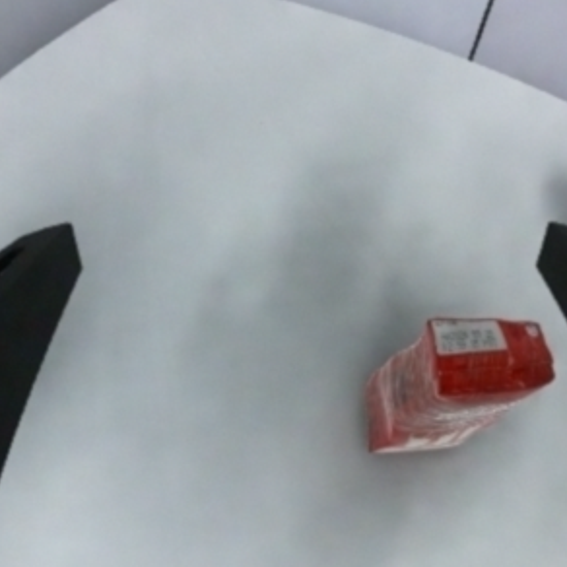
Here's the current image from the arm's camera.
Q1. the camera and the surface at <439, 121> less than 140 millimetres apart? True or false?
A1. False.

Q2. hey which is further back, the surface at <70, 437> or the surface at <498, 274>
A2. surface at <498, 274>

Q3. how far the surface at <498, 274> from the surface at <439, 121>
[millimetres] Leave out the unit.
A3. 142

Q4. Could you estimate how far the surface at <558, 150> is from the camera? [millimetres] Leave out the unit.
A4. 332

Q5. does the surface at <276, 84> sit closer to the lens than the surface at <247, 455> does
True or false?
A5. False.

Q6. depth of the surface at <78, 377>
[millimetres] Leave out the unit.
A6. 215

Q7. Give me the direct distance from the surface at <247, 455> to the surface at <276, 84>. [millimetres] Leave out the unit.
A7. 274

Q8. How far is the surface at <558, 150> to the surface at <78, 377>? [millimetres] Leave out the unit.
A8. 389

